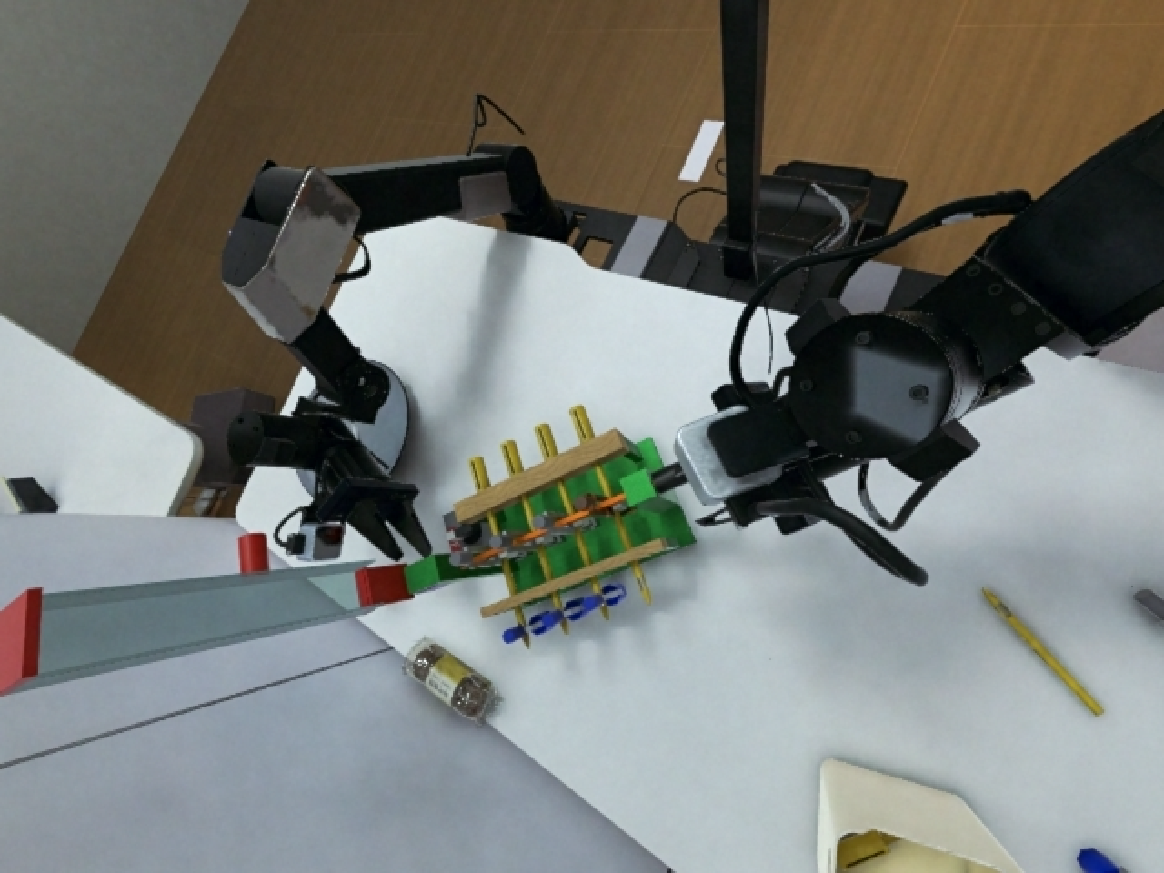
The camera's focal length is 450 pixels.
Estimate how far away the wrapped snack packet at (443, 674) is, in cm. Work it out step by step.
Actual span ≈ 13.2 cm
Edges: (409, 649), (492, 711)
Apparent span = √((492 - 409)² + (711 - 649)²) = 104 px
Depth = focal length × actual span / apparent span = 450 × 13.2 / 104 = 57.1 cm
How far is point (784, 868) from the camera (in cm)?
41.0
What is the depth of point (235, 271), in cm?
40.2
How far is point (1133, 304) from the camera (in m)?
0.17
